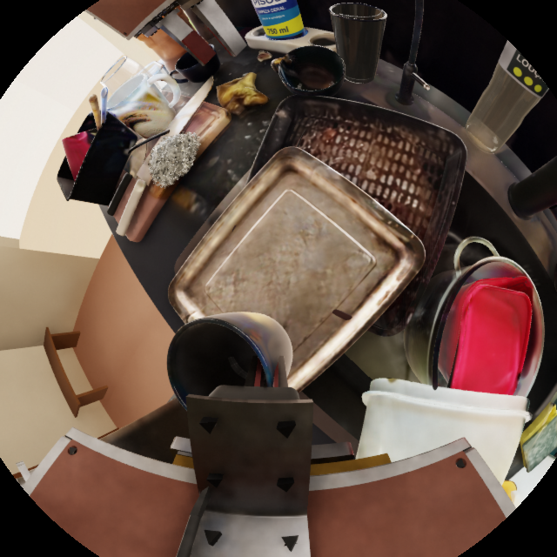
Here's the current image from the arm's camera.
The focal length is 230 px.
[request] Gripper-frame vertical error to the kitchen knife at (182,122)?
[reply] Up by 0.271 m.
[request] the depth at the small dark tap at (408,85)?
[reply] Around 0.186 m.
[request] How far does the arm still need to advance before the fingertips are even with the kitchen knife at (182,122)?
[reply] Around 0.219 m.
[request] If the gripper moves 0.3 m in the direction it points, is it still short of the stained metal baking tray at (312,218), or not?
[reply] No.
[request] What's the approach distance from the fingertips to the clear detergent bottle at (480,124)?
[reply] Around 0.075 m.
